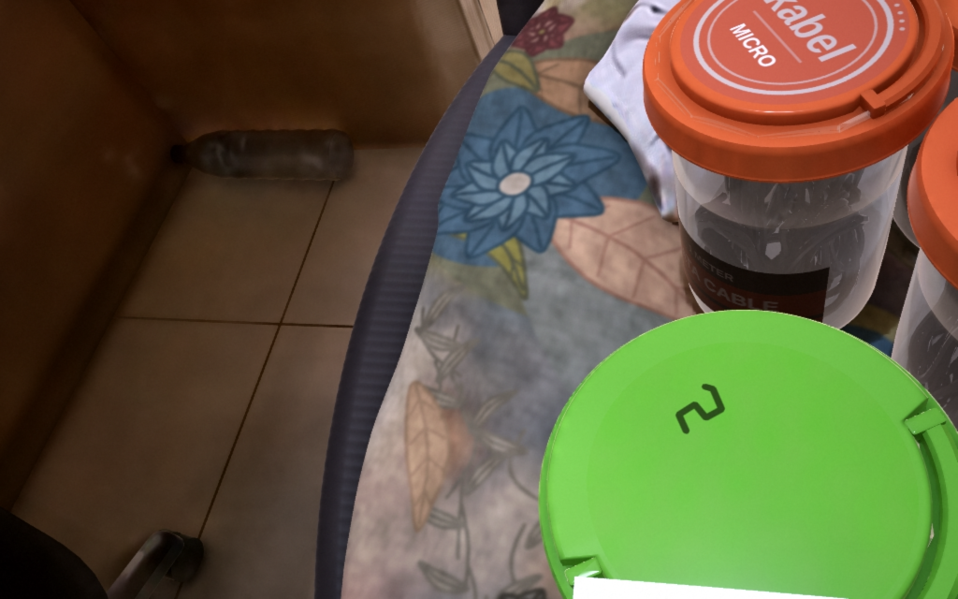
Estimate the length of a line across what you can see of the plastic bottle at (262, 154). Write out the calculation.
Real span ≈ 7.6 cm
Endpoints: (262, 130), (262, 178)
Apparent span = 178 − 130 = 48 px
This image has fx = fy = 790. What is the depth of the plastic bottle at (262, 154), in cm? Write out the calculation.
Depth = focal length × real span ÷ apparent span = 790 × 7.6 ÷ 48 = 125.1 cm
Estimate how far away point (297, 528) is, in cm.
94.9
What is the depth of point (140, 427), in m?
1.10
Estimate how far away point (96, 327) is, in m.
1.21
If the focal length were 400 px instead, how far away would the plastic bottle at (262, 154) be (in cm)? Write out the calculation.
Depth = focal length × real span ÷ apparent span = 400 × 7.6 ÷ 48 = 63.3 cm
